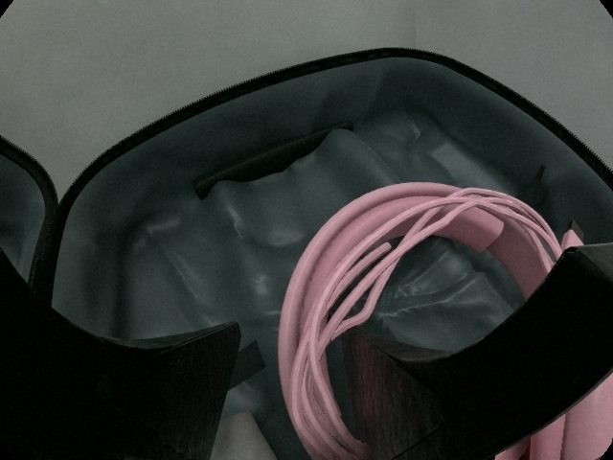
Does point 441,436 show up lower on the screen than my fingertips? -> Yes
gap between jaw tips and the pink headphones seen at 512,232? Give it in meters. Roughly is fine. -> 0.15 meters
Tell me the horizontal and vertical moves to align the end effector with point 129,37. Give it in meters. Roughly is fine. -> Left: 0.18 meters, up: 0.19 meters
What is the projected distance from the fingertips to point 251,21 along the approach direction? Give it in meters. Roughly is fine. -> 0.25 meters
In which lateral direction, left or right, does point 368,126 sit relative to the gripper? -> Right
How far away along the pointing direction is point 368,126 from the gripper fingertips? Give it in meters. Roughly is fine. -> 0.21 meters
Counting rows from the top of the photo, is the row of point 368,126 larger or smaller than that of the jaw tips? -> Smaller
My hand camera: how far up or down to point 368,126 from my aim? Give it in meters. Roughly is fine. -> Up: 0.06 meters
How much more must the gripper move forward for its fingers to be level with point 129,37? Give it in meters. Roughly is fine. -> 0.18 meters
